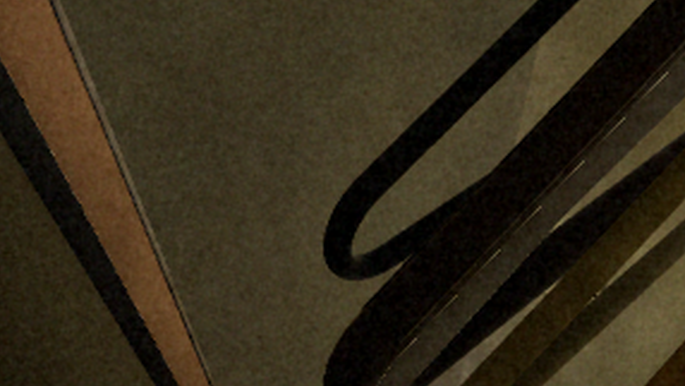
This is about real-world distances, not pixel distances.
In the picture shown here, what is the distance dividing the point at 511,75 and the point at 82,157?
1.449 feet

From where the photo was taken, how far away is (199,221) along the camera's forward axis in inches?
24.44

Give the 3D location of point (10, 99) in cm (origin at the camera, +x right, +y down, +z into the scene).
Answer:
(-23.1, -6.4, 48.4)

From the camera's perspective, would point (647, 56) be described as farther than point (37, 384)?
No

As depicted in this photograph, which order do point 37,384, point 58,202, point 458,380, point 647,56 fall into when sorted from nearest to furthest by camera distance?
point 647,56 → point 37,384 → point 58,202 → point 458,380

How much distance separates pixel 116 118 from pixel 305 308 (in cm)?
38.4

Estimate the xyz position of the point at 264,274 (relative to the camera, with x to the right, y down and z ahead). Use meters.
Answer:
(-0.084, 0.090, 0.725)

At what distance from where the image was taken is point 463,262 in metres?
0.128

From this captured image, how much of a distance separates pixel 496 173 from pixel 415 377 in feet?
0.162

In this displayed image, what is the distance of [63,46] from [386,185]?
0.456m

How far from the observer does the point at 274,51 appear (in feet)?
1.776

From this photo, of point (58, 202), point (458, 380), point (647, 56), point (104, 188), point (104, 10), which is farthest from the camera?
point (458, 380)

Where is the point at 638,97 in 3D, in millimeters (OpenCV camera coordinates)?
(60, -19, 133)

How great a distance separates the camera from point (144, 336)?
0.739 meters

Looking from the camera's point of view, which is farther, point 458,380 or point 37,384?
point 458,380

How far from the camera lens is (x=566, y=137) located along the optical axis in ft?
0.426

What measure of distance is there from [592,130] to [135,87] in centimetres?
42.2

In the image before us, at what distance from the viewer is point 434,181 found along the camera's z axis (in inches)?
30.76

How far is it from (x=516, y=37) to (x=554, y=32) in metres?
0.585

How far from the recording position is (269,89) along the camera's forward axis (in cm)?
56.4

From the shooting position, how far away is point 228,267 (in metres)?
0.685

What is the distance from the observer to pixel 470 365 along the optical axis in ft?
3.993
